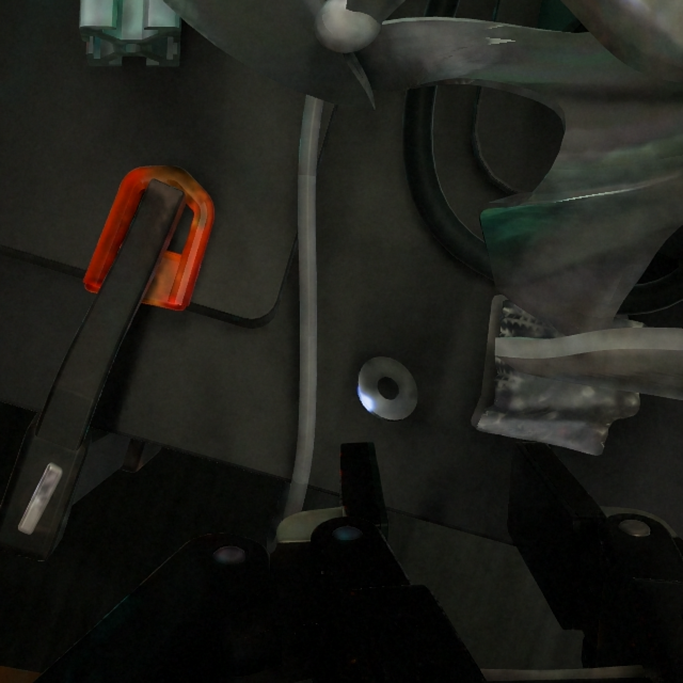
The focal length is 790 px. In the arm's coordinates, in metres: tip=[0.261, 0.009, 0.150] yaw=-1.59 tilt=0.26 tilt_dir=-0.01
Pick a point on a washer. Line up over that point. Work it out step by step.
Washer: at (399, 376)
Where the gripper would land: (401, 440)
Gap right in the image ≈ -0.001 m
Gap up in the image ≈ 0.020 m
Image right, in the arm's axes = (cos(yaw), sin(yaw)) = (cos(-1.59), sin(-1.59)) = (-0.019, -1.000)
Image up, in the arm's axes = (-sin(yaw), cos(yaw)) = (1.000, -0.019)
Move = gap right * image right + gap up * image up = -0.001 * (-0.019, -1.000) + 0.020 * (1.000, -0.019) = (0.020, 0.001) m
New position = tip + move = (0.261, 0.009) + (0.020, 0.001) = (0.281, 0.010) m
Distance to move = sqrt(0.020^2 + 0.001^2) = 0.02002 m
Lined up before the move (within 0.02 m)? 0.02002 >= 0.02, so no
